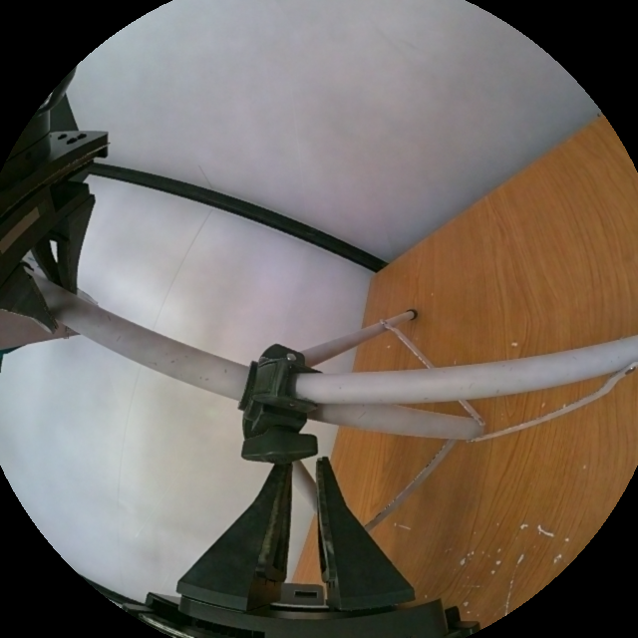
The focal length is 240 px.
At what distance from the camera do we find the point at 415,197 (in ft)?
1.33

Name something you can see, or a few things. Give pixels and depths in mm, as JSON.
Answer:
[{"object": "white music stand", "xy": [266, 382], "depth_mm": 95}]

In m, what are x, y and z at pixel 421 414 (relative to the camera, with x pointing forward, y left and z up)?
(0.140, -0.067, -0.062)

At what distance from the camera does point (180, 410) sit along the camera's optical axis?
41.7 cm

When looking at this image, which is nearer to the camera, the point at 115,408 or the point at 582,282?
the point at 582,282

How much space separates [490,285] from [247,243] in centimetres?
50.6

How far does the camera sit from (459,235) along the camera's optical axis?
33.3cm

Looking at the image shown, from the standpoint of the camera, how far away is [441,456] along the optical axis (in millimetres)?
169

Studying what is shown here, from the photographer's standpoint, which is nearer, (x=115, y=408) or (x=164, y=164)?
(x=115, y=408)

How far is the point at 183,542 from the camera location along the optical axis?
326 millimetres

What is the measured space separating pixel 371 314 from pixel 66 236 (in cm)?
54.7

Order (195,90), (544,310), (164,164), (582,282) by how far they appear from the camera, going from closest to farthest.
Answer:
(582,282) → (544,310) → (195,90) → (164,164)

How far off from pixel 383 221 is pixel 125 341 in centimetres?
52.4

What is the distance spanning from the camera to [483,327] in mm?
247

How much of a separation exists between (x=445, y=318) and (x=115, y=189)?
0.85m

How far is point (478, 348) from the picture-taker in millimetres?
247

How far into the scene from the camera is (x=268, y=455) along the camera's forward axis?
86 millimetres

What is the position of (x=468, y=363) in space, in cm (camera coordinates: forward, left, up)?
(25.4, -18.3, -5.4)
